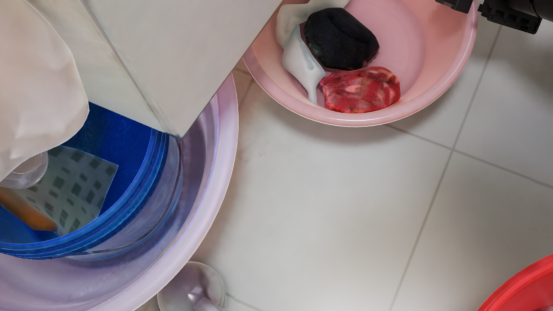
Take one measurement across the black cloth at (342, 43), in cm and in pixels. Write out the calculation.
True size ≈ 10.9 cm
Endpoints: (312, 13), (364, 65)
Size in the image = √((364 − 312)² + (65 − 13)²) = 74 px
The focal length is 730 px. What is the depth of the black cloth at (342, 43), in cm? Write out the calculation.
Distance from the camera = focal length × true size / size in the image = 730 × 10.9 / 74 = 107.5 cm
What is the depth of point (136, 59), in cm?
54.7
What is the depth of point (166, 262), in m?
0.800
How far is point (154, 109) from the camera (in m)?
0.647
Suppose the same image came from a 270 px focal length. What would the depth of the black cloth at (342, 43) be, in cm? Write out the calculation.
Distance from the camera = focal length × true size / size in the image = 270 × 10.9 / 74 = 39.8 cm
